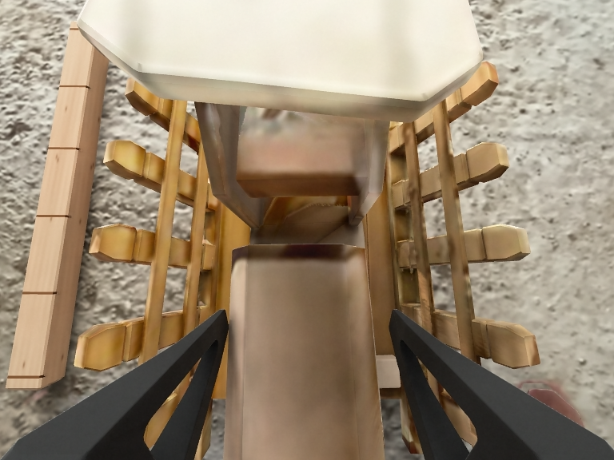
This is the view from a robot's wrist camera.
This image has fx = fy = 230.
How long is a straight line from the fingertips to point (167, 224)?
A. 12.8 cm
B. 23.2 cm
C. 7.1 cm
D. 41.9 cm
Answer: A.
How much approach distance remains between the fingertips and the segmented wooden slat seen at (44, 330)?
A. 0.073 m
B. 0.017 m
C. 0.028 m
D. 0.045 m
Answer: A.
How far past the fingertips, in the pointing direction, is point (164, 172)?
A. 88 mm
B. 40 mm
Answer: A.
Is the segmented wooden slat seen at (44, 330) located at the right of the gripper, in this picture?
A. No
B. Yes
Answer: A.
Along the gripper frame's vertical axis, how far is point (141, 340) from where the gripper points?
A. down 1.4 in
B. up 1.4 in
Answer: A.
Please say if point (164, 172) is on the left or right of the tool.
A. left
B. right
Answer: A.
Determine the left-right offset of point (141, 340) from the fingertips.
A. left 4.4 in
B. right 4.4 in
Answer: A.
